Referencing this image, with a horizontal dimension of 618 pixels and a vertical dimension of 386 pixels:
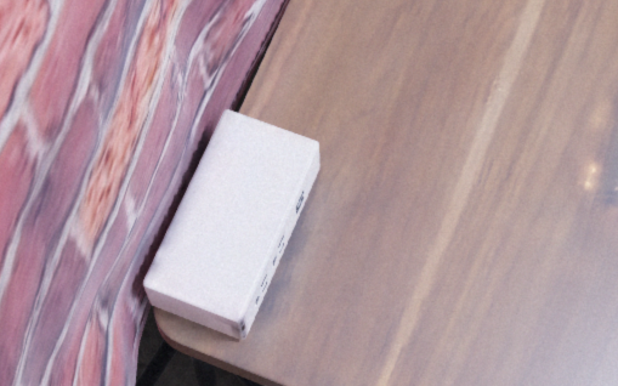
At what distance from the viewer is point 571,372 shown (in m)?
0.92

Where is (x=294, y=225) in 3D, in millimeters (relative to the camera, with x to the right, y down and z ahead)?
(-10, 22, 951)

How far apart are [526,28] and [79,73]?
476 mm

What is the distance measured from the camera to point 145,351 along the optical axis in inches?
71.66

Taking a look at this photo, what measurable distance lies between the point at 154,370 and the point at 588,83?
57.8 centimetres

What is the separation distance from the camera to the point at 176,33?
2.694ft

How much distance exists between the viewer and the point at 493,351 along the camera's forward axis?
92.8 cm

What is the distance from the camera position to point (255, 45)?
1.02 meters

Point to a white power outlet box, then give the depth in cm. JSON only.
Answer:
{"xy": [225, 209], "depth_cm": 91.5}

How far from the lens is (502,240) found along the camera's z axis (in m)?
0.96

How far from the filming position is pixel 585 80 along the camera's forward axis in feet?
3.30

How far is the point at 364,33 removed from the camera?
102.0cm

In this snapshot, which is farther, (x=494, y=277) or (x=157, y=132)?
(x=494, y=277)

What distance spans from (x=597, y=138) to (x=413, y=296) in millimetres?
182

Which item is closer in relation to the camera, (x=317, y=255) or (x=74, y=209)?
(x=74, y=209)

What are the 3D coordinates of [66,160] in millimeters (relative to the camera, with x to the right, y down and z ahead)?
(-116, -15, 651)

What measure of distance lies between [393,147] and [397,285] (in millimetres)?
105

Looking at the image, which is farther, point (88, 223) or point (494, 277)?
point (494, 277)
